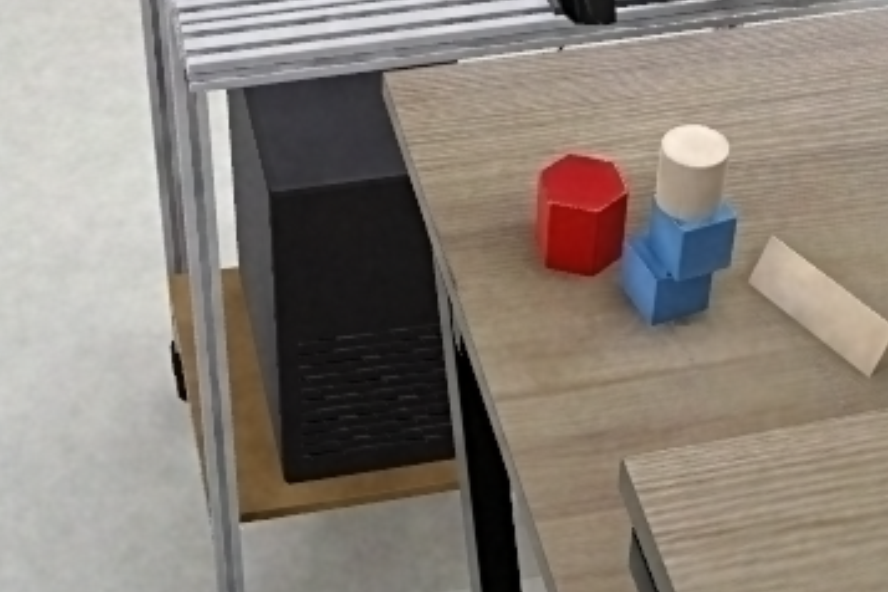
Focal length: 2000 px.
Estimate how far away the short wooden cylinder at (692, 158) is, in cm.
86.6
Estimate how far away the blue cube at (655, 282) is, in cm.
91.3
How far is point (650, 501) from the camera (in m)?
0.641
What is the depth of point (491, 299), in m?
0.909
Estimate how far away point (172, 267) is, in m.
1.726
